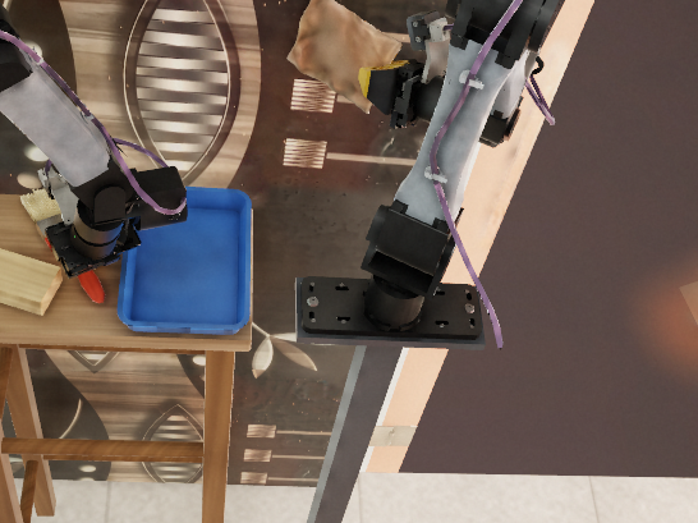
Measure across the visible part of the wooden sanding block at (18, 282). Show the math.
Actual span ≈ 6.8 cm
Edges: (11, 306), (27, 257)
Apparent span = sqrt((27 - 11)^2 + (306 - 257)^2) = 52 px
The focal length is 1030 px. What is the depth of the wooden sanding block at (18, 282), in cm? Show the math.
Distance = focal length * actual span / apparent span = 1030 * 6.8 / 52 = 134.7 cm
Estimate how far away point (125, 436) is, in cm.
226.4
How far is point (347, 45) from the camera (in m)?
1.308
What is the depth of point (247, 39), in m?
1.369
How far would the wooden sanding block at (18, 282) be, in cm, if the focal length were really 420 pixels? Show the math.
Distance = focal length * actual span / apparent span = 420 * 6.8 / 52 = 54.9 cm
